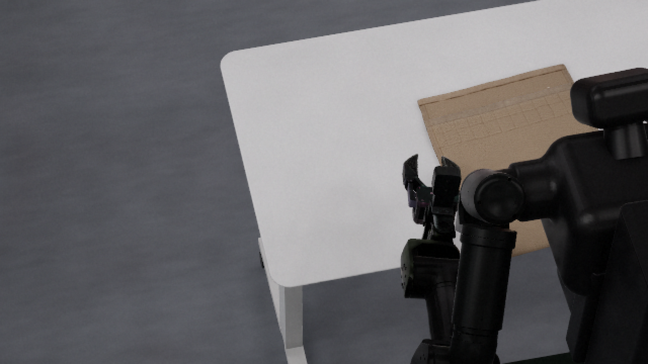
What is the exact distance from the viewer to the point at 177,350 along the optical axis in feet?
14.718

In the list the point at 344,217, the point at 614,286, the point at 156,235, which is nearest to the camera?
the point at 614,286

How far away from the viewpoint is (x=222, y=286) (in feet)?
15.060

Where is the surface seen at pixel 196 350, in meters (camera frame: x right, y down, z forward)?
(-0.301, 0.399, 4.486)

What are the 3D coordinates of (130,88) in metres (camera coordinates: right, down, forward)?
(-0.507, -0.245, 4.952)

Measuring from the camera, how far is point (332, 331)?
4.515 metres

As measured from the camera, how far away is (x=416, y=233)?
12.214 feet

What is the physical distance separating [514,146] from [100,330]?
4.004ft

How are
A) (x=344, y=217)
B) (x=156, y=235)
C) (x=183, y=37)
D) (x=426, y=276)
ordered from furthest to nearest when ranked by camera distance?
(x=183, y=37) → (x=156, y=235) → (x=344, y=217) → (x=426, y=276)

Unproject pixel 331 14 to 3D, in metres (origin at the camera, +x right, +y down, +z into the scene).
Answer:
(0.020, -0.451, 5.097)

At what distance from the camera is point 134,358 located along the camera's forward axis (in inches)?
176.13

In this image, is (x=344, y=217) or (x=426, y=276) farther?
(x=344, y=217)

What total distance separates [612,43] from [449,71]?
1.165 feet

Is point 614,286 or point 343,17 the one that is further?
point 343,17

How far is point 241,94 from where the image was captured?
12.862ft

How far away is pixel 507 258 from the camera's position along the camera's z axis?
312.3 cm

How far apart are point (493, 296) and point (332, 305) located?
1471 mm

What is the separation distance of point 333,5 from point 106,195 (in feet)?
2.785

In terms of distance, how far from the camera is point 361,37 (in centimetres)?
400.9

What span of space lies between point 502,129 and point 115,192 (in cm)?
126.5

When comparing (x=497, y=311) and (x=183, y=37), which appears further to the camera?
(x=183, y=37)

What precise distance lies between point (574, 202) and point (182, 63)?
6.969ft

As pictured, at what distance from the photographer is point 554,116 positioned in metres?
3.883
